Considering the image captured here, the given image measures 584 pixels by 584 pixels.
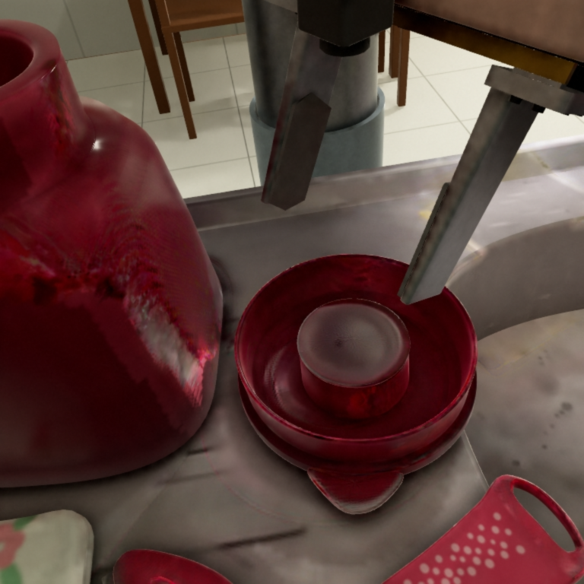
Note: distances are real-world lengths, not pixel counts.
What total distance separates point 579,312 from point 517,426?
0.130 metres

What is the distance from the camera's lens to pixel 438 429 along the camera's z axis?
0.856ft

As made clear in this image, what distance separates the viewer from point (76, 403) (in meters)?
0.243

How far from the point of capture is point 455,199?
0.195 meters

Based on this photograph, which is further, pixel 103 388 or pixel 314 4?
pixel 103 388

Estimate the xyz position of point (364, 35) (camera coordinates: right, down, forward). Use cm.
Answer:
(2.3, -8.2, 17.4)

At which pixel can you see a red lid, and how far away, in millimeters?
(339, 392), 281 millimeters

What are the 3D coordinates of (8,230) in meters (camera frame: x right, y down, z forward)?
(-0.104, -0.022, 0.201)

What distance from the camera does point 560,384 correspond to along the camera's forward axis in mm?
408

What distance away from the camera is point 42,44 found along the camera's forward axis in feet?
0.727

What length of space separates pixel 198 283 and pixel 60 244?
0.114m

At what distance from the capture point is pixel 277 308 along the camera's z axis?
335 mm

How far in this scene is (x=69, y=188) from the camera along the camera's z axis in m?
0.216

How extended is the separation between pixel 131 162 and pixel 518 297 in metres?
0.316

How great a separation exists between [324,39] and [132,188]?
11.4 cm

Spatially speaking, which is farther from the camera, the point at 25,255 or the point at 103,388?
the point at 103,388

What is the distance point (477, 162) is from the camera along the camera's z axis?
0.187 metres
